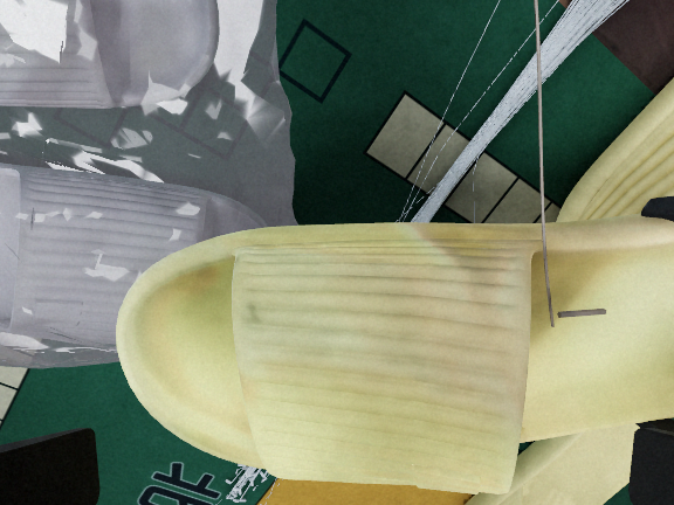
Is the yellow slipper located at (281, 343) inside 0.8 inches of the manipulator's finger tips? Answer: no
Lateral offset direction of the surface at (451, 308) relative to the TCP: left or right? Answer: right
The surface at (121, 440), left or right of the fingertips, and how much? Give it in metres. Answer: left: 0.172 metres
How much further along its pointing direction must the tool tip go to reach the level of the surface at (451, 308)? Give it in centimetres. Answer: 3.1 centimetres
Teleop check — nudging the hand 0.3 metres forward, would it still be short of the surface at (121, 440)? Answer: no
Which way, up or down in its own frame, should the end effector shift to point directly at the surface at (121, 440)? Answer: down
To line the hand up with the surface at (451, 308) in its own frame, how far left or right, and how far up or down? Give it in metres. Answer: right: 0.023 metres / up: 0.021 metres
